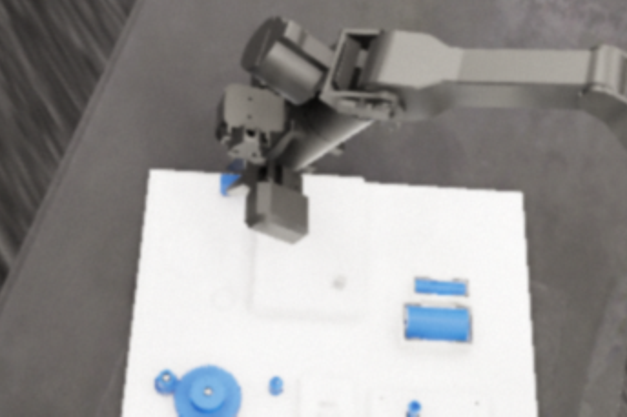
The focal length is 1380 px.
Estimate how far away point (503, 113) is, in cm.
150.0
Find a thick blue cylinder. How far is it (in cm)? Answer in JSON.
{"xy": [441, 328], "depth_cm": 130.6}
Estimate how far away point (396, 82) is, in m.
1.176
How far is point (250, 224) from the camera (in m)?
1.265
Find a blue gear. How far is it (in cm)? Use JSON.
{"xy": [219, 381], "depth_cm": 126.3}
